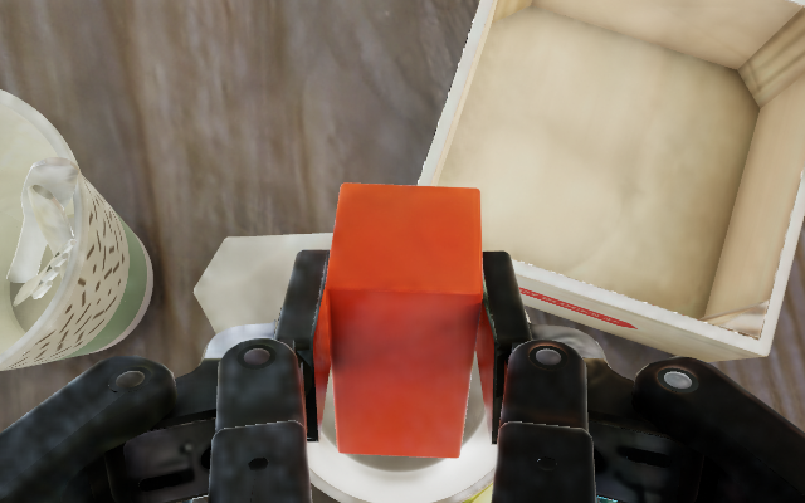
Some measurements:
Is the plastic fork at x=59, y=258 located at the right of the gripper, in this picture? No
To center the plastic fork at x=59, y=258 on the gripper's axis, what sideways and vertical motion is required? Move 3.5 inches left and 0.5 inches down.
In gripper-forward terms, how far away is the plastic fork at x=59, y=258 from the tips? Something like 1.5 inches.
